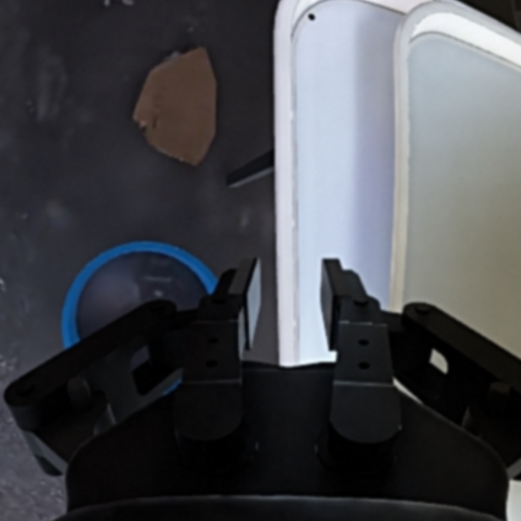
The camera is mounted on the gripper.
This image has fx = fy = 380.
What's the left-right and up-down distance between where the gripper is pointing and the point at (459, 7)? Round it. Right 0.13 m; up 0.16 m.
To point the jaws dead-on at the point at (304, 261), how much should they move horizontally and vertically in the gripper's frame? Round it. Right 0.01 m; down 0.02 m.
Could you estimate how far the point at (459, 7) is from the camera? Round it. 0.23 m.
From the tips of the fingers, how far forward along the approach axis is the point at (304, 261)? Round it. 0.08 m.
